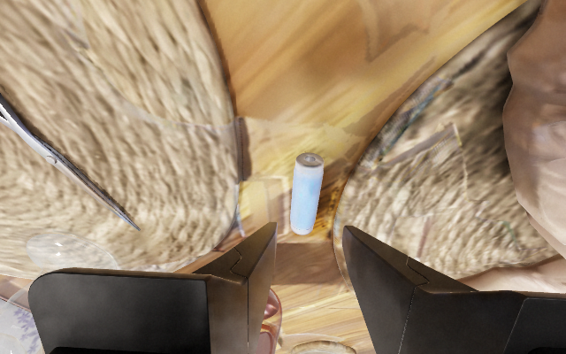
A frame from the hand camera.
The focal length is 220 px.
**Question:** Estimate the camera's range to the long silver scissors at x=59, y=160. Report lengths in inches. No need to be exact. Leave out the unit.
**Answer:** 5

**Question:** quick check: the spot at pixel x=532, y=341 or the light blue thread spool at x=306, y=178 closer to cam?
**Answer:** spot at pixel x=532, y=341

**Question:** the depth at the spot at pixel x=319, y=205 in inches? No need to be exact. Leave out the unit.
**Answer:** 6

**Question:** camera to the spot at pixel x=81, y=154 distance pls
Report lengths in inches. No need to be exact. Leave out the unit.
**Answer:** 5

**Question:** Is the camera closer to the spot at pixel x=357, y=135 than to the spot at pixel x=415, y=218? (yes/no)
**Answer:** yes

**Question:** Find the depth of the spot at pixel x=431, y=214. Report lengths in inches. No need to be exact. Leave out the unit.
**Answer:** 6

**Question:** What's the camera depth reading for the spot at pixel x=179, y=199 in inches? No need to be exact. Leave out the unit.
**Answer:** 6

